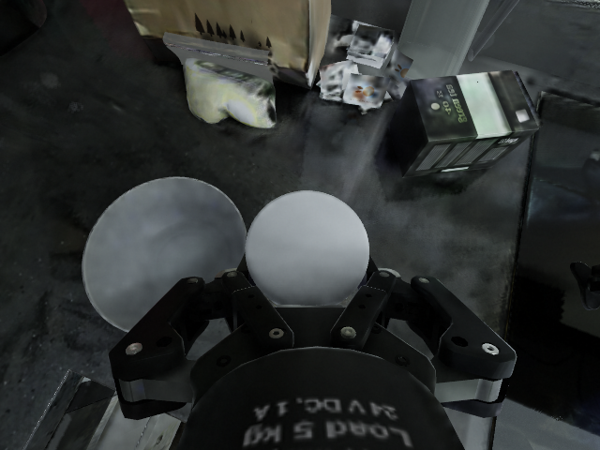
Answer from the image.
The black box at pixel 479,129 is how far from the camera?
333 millimetres
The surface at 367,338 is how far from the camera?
109 millimetres
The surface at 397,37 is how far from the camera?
497 millimetres
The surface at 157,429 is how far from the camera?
759 millimetres
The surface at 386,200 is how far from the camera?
401 millimetres
